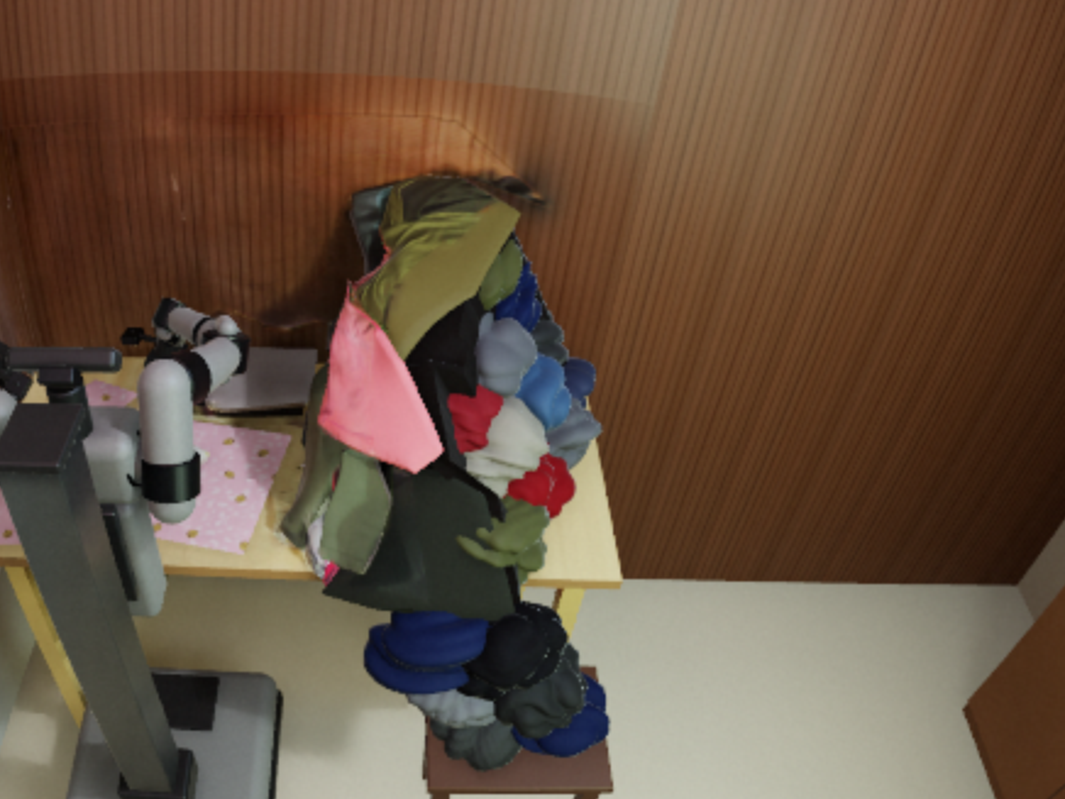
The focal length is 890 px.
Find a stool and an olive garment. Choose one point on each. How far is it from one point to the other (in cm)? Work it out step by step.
Stool: pixel (553, 778), depth ~ 170.6 cm
Olive garment: pixel (457, 243), depth ~ 164.8 cm
Offset across the image ~ 105.7 cm
Depth offset = 170.6 - 164.8 = 5.8 cm
Distance = sqrt(offset across the image**2 + depth offset**2) = sqrt(105.7**2 + 5.8**2) = 105.9 cm
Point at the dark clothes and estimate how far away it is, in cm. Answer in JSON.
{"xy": [514, 695], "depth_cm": 159.5}
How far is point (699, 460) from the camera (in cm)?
238.4
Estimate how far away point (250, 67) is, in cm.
150.1
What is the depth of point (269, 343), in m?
1.98
